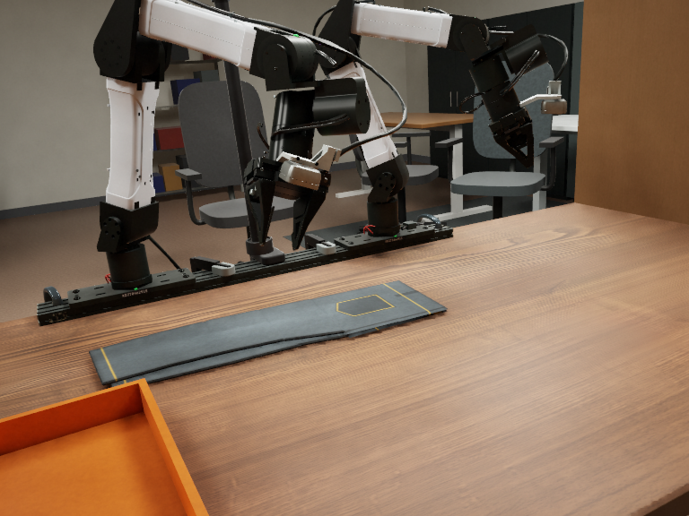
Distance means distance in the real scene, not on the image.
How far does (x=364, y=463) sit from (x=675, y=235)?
90.4 centimetres

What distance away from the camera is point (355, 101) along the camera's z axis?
0.72 metres

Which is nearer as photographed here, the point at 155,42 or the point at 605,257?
the point at 155,42

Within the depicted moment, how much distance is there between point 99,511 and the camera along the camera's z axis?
48.5 cm

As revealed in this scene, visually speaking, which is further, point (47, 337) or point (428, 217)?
point (428, 217)

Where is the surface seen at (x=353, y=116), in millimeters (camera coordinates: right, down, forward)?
(12, -177, 724)

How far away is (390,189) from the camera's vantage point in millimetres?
1116

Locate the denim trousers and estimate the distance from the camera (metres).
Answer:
(330,323), 0.813 metres

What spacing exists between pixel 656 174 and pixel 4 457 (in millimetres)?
1263

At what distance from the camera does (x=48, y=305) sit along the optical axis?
36.93 inches

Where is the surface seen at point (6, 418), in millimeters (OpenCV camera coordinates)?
(-333, 159, 570)

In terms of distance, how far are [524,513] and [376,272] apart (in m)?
0.62

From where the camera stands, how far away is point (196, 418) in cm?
62.0

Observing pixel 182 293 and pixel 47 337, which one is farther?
pixel 182 293

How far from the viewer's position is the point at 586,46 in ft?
4.38

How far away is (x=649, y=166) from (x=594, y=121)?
0.579ft

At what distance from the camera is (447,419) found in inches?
23.06

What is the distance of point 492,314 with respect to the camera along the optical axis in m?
0.83
